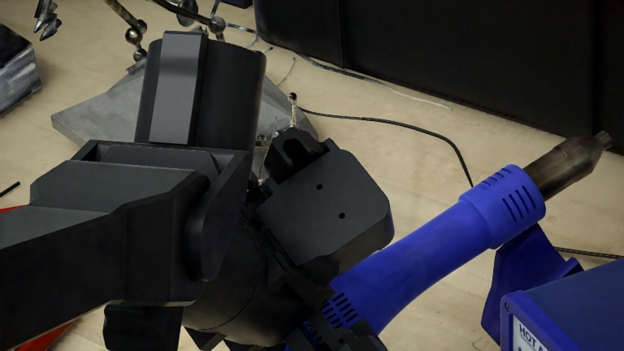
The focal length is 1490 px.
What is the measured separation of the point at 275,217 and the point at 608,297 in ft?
0.64

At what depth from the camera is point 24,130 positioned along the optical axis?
1283 mm

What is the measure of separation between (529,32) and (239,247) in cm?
54.3

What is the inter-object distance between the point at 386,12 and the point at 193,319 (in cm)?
61.9

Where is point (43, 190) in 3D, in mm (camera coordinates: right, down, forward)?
(-106, 6, 590)

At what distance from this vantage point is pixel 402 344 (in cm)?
100.6

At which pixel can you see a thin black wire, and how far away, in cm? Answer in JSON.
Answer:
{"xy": [363, 118], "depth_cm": 125.6}

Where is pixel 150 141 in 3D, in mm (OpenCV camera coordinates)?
(-73, -15, 672)

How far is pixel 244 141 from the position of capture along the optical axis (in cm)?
69.2

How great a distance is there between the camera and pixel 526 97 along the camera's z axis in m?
1.21

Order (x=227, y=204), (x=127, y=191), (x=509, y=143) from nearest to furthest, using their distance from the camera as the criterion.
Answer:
(x=127, y=191) → (x=227, y=204) → (x=509, y=143)

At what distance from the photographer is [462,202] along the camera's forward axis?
0.86 m

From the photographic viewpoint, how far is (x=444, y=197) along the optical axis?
1.15 meters

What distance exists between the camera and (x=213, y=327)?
710mm

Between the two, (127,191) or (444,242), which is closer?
(127,191)

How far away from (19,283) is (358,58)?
84.9 cm

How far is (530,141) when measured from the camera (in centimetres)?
121.0

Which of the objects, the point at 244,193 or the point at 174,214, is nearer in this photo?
the point at 174,214
